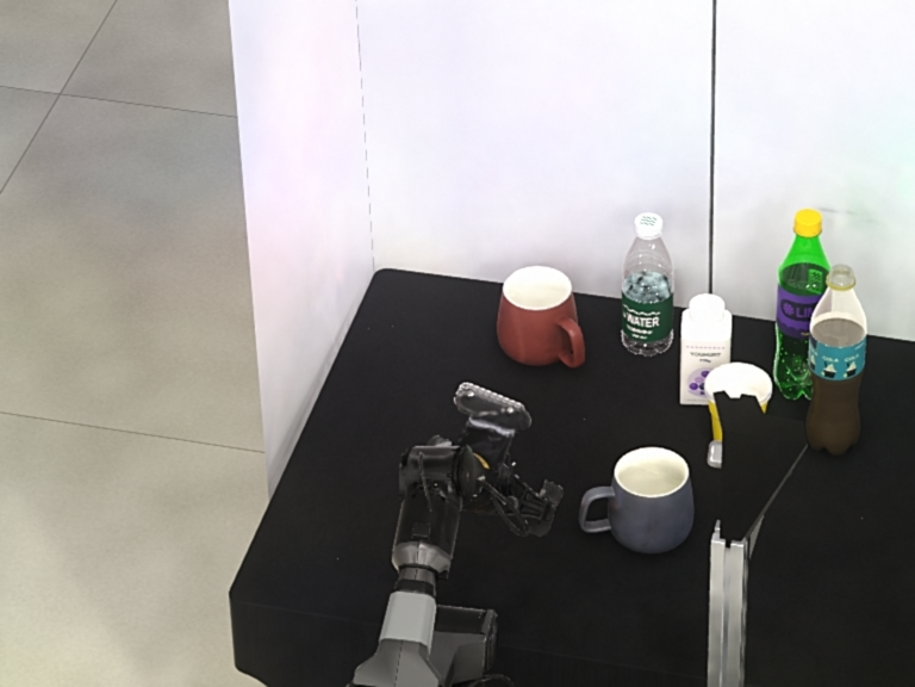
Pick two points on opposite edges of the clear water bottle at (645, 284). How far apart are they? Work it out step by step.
Actual size ~ 5.8 cm
Edges: (622, 284), (673, 284)
Apparent size = 673 - 622 = 51 px
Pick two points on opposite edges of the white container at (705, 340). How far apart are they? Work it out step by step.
Actual size ~ 13.2 cm
Edges: (704, 404), (707, 294)
Apparent size = sqrt((707 - 704)**2 + (404 - 294)**2) = 110 px
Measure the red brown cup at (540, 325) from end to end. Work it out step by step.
Actual size ~ 11.5 cm
Edges: (540, 267), (540, 364)
Apparent size = 364 - 267 = 97 px
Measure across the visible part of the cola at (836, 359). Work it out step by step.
Actual size ~ 6.1 cm
Edges: (809, 357), (864, 361)
Apparent size = sqrt((864 - 809)**2 + (361 - 357)**2) = 55 px
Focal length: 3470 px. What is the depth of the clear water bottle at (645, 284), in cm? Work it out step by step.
Distance from the camera = focal length * actual size / apparent size = 3470 * 5.8 / 51 = 394.6 cm
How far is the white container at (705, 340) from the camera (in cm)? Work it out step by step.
Distance from the camera = focal length * actual size / apparent size = 3470 * 13.2 / 110 = 416.4 cm
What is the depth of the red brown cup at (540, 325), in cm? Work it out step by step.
Distance from the camera = focal length * actual size / apparent size = 3470 * 11.5 / 97 = 411.4 cm
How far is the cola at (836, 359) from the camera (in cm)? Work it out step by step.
Distance from the camera = focal length * actual size / apparent size = 3470 * 6.1 / 55 = 384.9 cm
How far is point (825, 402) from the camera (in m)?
3.824
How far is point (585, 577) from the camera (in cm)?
372.9
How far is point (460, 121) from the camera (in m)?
3.998
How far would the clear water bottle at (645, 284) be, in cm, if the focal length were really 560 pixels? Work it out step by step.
Distance from the camera = focal length * actual size / apparent size = 560 * 5.8 / 51 = 63.7 cm
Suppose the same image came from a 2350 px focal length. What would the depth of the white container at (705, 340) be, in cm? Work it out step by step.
Distance from the camera = focal length * actual size / apparent size = 2350 * 13.2 / 110 = 282.0 cm
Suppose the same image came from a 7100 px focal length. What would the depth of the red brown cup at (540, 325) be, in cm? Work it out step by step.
Distance from the camera = focal length * actual size / apparent size = 7100 * 11.5 / 97 = 841.8 cm
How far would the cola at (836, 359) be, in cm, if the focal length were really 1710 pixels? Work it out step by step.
Distance from the camera = focal length * actual size / apparent size = 1710 * 6.1 / 55 = 189.7 cm
